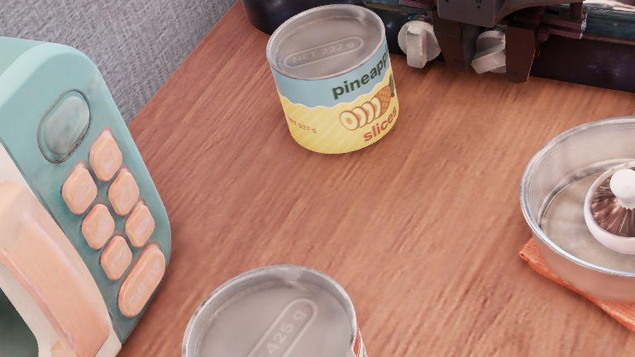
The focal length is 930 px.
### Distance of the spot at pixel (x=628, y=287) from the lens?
Close to 38.8cm.

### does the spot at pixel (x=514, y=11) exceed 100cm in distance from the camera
no

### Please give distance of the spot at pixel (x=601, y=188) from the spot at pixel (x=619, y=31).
It comes to 10.7cm.

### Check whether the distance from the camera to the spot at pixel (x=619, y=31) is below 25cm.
no

